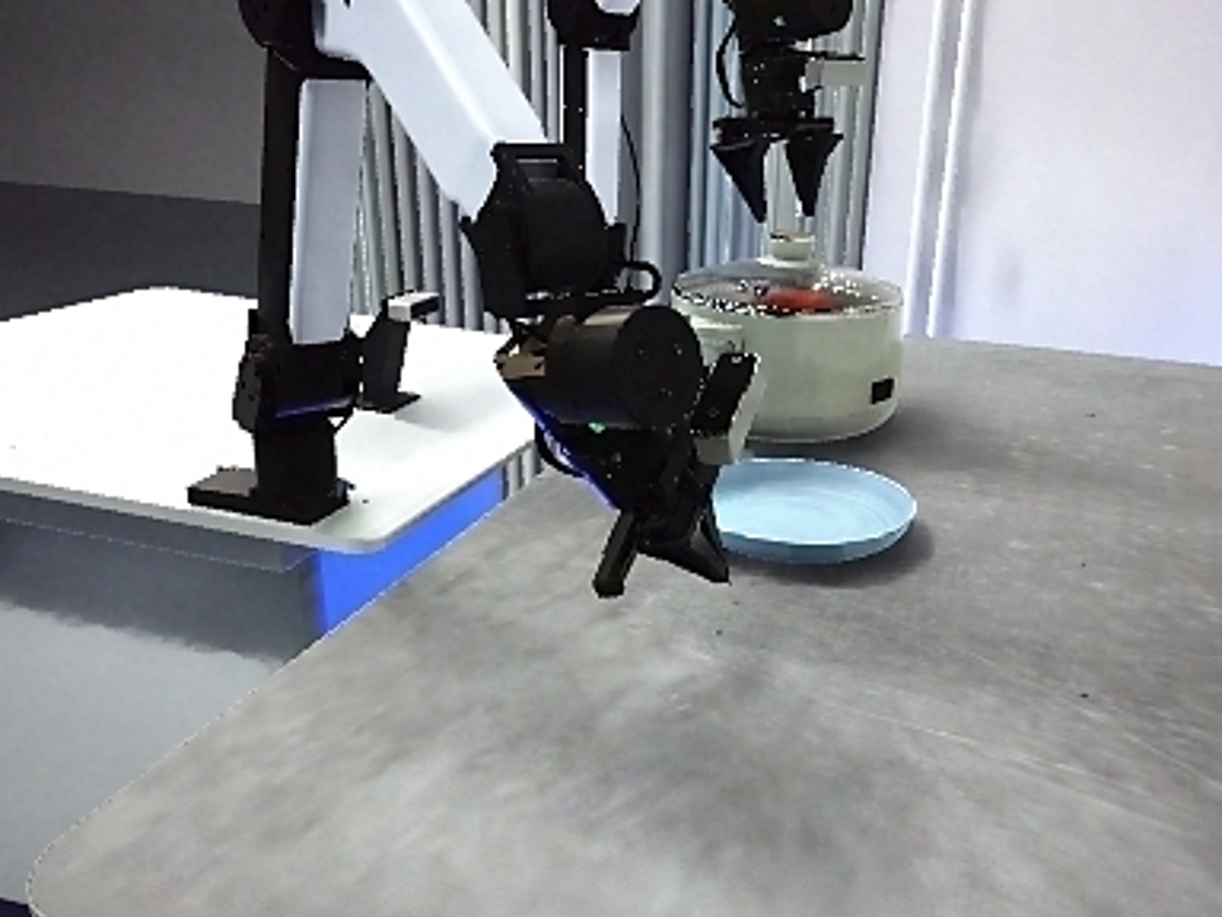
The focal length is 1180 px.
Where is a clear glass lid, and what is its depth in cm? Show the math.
Location: (765, 288)
Opposite edges: (677, 273), (874, 273)
Size in the image = 874 - 677 = 197 px
True size: about 20.2 cm
Depth = focal length * true size / size in the image = 1180 * 20.2 / 197 = 121.0 cm
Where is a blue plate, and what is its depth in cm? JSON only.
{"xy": [841, 504], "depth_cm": 102.2}
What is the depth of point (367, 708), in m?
0.689
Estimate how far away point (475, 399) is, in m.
1.258
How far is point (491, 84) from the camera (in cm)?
63.0
